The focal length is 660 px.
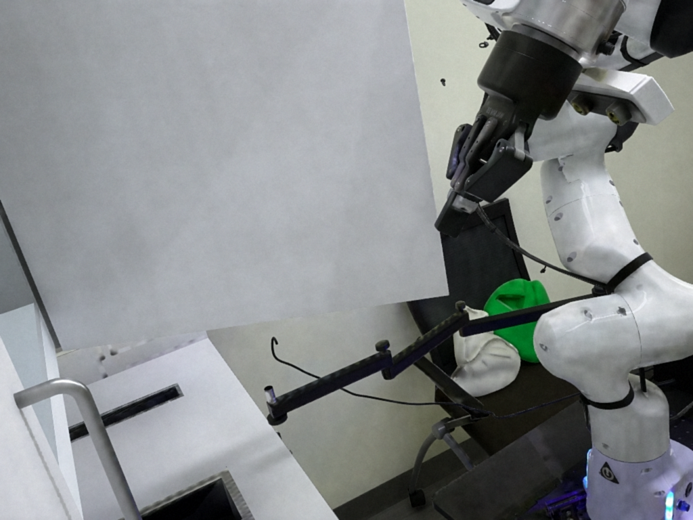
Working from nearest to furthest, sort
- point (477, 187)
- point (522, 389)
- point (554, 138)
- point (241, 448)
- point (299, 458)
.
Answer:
point (477, 187), point (554, 138), point (241, 448), point (522, 389), point (299, 458)

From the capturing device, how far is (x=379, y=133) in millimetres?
640

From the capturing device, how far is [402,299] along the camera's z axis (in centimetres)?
70.9

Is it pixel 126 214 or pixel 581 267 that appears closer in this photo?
pixel 126 214

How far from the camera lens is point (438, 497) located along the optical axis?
49.73 inches

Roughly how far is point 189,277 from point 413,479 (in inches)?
65.50

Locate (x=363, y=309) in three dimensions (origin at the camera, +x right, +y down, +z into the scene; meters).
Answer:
(0.053, 0.152, 2.034)

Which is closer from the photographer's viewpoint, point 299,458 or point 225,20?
point 225,20

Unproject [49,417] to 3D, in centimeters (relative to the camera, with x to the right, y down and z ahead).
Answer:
(-22.9, 12.1, 51.2)

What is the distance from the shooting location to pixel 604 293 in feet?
4.442

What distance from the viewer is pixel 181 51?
2.040 feet

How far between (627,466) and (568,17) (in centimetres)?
73.1

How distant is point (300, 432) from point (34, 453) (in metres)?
1.814

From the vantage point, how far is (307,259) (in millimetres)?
698

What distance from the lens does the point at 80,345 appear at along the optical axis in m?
0.758

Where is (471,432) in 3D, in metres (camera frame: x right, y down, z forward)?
(0.341, 0.472, 1.813)

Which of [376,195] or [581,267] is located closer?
[376,195]

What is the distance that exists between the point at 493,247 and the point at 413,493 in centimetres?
86.5

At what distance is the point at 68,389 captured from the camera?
0.992 ft

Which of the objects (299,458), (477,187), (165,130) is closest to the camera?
(477,187)

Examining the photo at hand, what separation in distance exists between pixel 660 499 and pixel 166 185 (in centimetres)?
84.7

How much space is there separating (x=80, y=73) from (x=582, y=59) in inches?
18.12

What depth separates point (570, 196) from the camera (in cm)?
98.9
